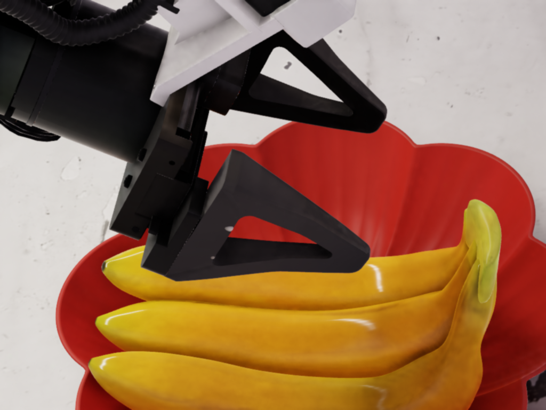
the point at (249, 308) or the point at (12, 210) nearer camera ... The point at (249, 308)
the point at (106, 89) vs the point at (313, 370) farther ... The point at (313, 370)
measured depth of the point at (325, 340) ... 777 mm
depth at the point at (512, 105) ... 920 mm
